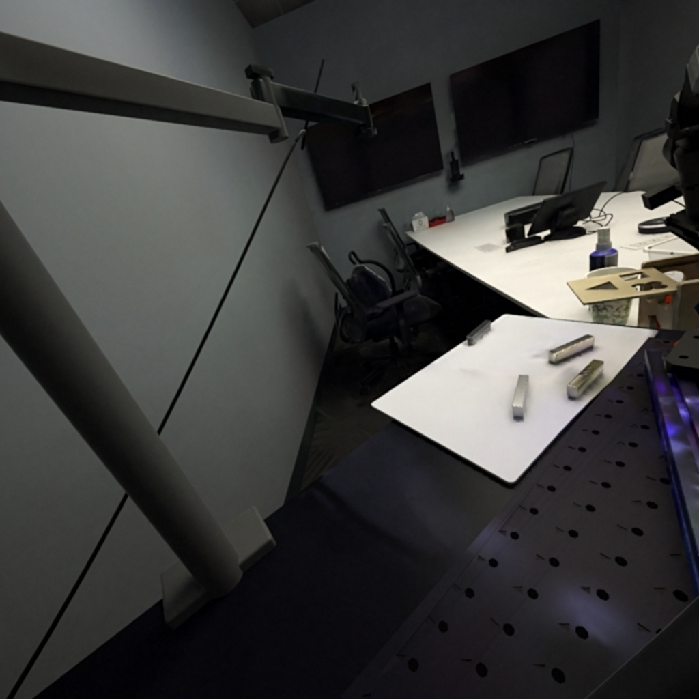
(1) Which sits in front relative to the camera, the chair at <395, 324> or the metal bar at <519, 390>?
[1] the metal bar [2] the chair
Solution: [1]
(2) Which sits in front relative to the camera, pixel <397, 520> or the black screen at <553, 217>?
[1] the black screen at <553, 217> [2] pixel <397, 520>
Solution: [2]
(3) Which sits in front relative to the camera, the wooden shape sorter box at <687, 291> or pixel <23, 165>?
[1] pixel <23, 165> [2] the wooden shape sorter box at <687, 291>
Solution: [2]
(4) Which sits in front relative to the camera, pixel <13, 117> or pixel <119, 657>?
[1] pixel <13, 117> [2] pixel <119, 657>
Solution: [2]
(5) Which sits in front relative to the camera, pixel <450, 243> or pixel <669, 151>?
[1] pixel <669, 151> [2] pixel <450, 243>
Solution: [1]
